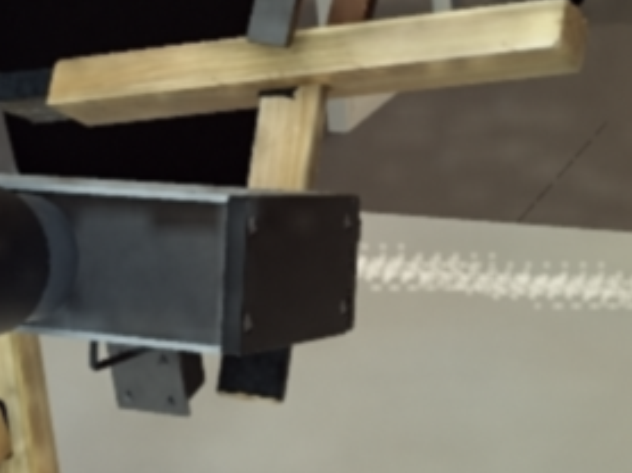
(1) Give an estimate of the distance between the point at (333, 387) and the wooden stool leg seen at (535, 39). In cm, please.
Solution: 51.9cm
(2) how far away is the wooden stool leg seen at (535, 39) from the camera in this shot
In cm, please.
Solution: 60.6cm
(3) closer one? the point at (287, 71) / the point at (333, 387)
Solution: the point at (287, 71)
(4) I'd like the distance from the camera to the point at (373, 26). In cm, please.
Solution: 63.1cm
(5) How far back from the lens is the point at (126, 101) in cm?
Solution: 67.2cm
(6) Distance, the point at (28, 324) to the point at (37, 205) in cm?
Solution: 3.7cm
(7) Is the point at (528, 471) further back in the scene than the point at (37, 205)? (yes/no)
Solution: yes
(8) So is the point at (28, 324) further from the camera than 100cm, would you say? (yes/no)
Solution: no
